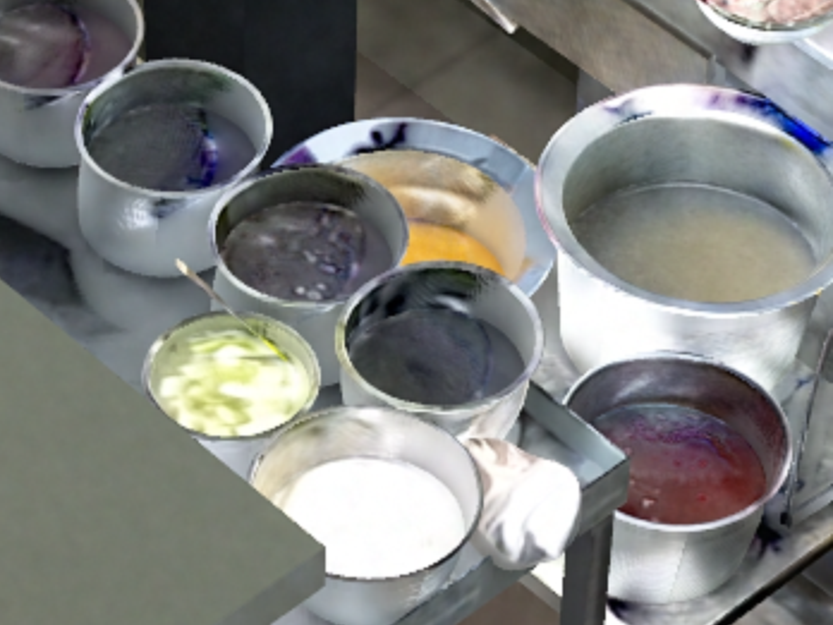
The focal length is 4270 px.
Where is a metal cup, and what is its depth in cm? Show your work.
Location: (128, 144)
Opposite edges: (126, 270), (196, 60)
Span in pixels = √((196 − 126)² + (270 − 60)²) = 221 px
Physical span ≈ 18.7 cm
Distance = focal length × physical span ÷ span in pixels = 4270 × 18.7 ÷ 221 = 361.3 cm
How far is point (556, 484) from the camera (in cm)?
328.1
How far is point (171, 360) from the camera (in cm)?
335.5
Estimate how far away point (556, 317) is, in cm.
387.9
